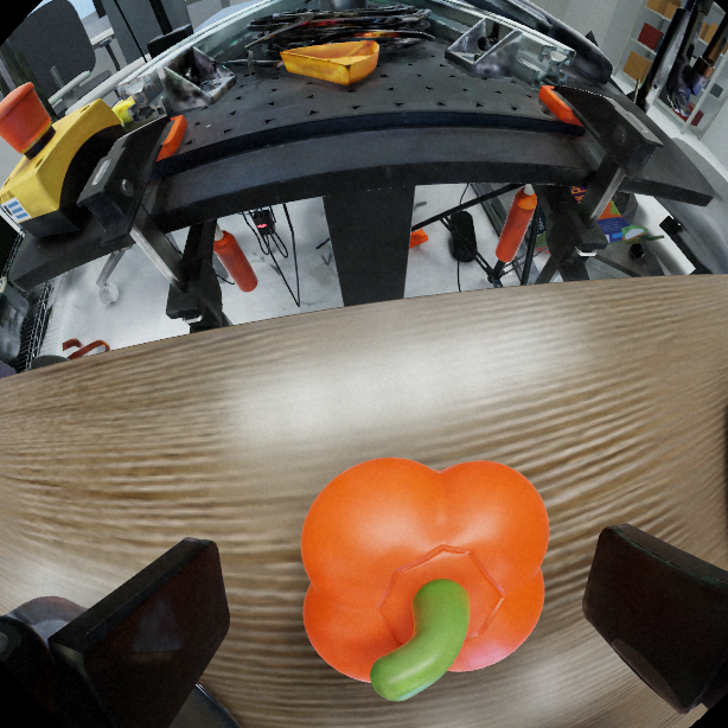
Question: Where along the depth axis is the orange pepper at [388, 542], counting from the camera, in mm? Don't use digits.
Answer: forty-four millimetres

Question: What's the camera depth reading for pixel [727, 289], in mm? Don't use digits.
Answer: one hundred twenty-one millimetres

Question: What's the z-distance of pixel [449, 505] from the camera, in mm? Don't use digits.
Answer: forty-seven millimetres

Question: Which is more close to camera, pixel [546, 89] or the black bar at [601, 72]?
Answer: pixel [546, 89]

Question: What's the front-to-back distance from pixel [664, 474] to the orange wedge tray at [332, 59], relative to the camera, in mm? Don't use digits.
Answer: eighty millimetres

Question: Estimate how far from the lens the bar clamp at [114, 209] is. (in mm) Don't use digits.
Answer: one hundred seven millimetres

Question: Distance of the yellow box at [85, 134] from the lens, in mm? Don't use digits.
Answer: one hundred twenty-two millimetres

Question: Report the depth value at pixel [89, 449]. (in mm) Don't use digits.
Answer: one hundred seven millimetres

